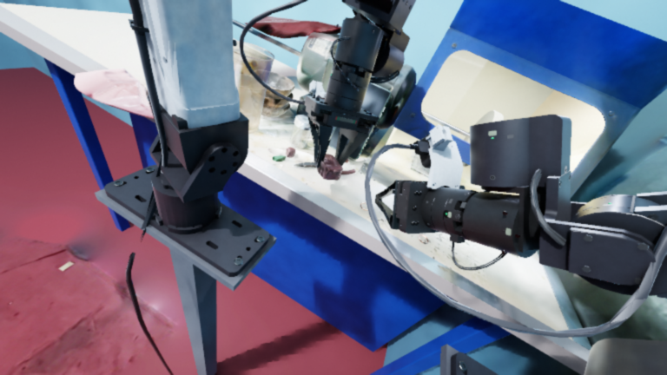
Question: How much is the distance from the dark red cloth near 302,29 to the pink plastic bag near 115,87? Roughly is fine.
Answer: 41 cm

Question: Estimate how far from the lens the small round lidded container near 296,138 is. Roughly is fine.
Answer: 51 cm

Question: How far away from the viewer does the pink plastic bag near 115,87 sit? Roughly is fine.
Answer: 43 cm

Question: I want to know how far the dark red cloth near 302,29 is from the camera. Roughly is fine.
Answer: 57 cm

Question: How far away from the viewer does pixel 269,262 sit? Roughly is fine.
Answer: 108 cm

Question: Say the depth of pixel 373,322. Roughly is fine.
Answer: 98 cm

Question: What's the range from the camera to pixel 292,264? Roughly is fine.
Answer: 101 cm

